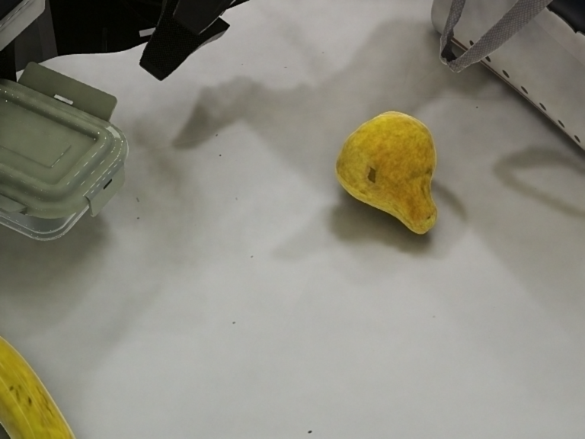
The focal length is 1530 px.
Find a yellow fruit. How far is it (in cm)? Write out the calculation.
Location: (388, 165)
Endpoints: (375, 207), (423, 124)
Span in the image = √((423 - 375)² + (207 - 124)²) = 96 px
True span ≈ 7.0 cm
Depth = focal length × true span / span in the image = 1530 × 7.0 / 96 = 111.6 cm
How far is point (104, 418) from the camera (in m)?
1.006
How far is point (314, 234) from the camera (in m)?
1.117
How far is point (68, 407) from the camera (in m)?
1.011
